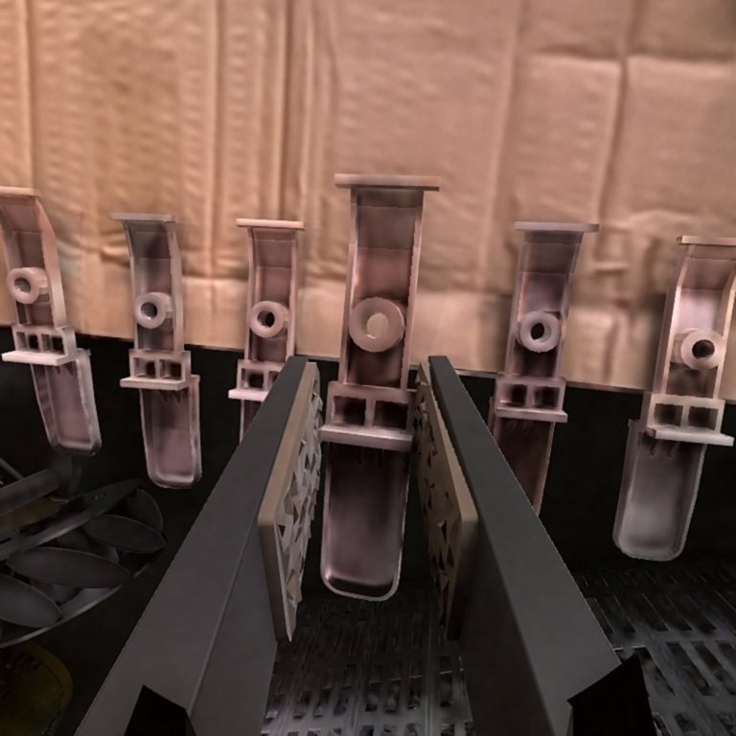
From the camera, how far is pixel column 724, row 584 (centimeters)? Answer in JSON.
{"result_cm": 40.3}
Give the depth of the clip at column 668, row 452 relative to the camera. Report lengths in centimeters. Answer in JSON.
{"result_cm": 13.0}
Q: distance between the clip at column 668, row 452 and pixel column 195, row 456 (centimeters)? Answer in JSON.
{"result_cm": 16.3}
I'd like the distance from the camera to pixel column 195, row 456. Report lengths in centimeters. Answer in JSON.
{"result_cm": 15.5}
